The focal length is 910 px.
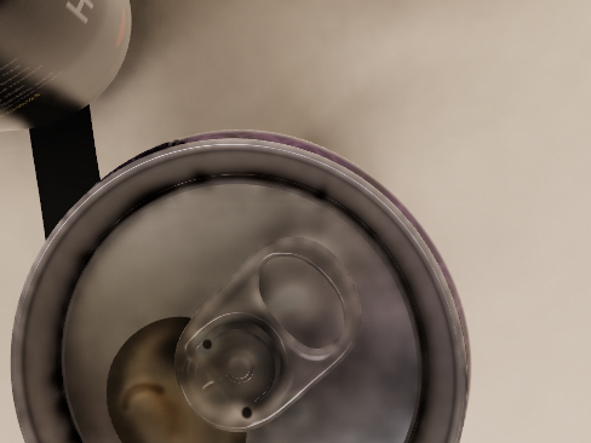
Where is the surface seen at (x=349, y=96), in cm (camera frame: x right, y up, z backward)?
(1.5, 3.6, -26.0)

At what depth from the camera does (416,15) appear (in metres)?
0.26

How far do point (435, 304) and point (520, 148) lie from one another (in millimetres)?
162

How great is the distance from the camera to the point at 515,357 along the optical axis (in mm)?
259

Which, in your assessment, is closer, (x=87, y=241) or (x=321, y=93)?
(x=87, y=241)

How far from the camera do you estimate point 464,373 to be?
10.4 cm

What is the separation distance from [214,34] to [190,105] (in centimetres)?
2.2

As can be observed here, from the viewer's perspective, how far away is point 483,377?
0.26 metres

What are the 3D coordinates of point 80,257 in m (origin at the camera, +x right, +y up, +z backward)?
(-0.026, -0.004, -0.111)

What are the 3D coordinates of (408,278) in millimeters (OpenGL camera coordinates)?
(14, -7, -109)

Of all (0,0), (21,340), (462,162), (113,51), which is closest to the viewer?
(21,340)

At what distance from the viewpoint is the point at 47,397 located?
0.360 ft

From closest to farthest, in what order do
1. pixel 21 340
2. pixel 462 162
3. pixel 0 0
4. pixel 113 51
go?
pixel 21 340 → pixel 0 0 → pixel 113 51 → pixel 462 162

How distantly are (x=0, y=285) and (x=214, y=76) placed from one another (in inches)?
3.42

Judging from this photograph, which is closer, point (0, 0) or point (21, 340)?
point (21, 340)

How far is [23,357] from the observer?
0.351 feet

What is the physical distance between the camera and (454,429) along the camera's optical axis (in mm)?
104

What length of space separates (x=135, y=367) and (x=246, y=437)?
16mm

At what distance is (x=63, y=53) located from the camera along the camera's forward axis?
0.20 m

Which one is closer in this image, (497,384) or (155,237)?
(155,237)

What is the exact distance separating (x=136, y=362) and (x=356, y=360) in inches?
1.05

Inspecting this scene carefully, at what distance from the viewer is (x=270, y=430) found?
0.356ft

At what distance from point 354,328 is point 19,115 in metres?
0.14
